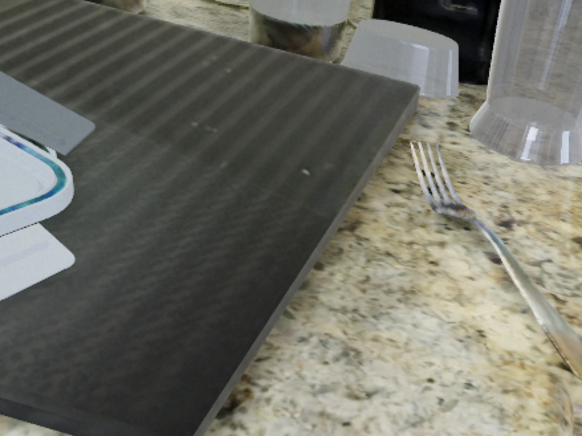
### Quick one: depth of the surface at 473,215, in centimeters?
47.6 cm

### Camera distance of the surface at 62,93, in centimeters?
53.5 cm

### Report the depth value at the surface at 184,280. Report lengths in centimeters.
38.4 cm

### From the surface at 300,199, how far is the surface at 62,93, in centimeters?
17.3 cm

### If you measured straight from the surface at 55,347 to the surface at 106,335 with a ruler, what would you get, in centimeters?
1.9 cm

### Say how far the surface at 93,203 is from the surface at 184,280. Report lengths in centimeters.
7.7 cm

